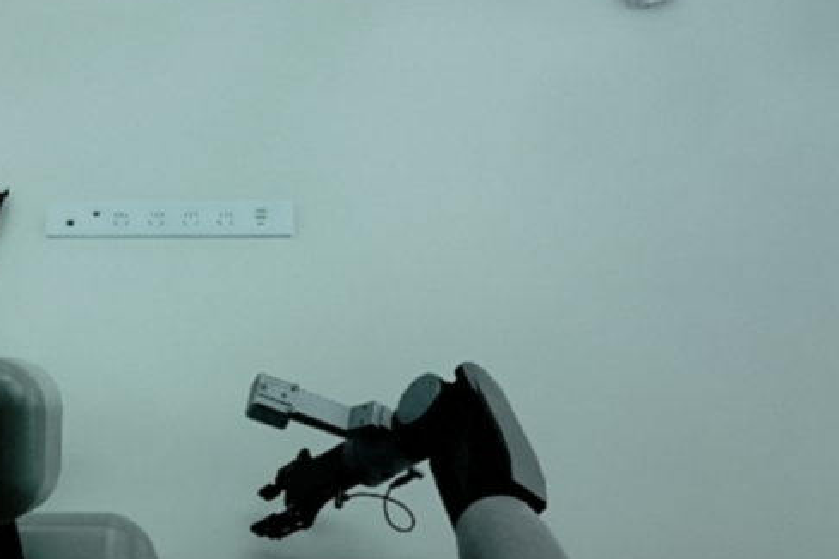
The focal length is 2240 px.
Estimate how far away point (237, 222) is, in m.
2.696
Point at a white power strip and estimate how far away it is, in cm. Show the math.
Location: (115, 211)
Endpoints: (46, 219), (292, 219)
Size in the image = 292 - 46 = 246 px
Real size: about 29.8 cm
Distance from the camera = focal length * real size / size in the image = 2240 * 29.8 / 246 = 271.3 cm
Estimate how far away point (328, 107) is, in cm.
284.4
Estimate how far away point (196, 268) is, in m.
2.649
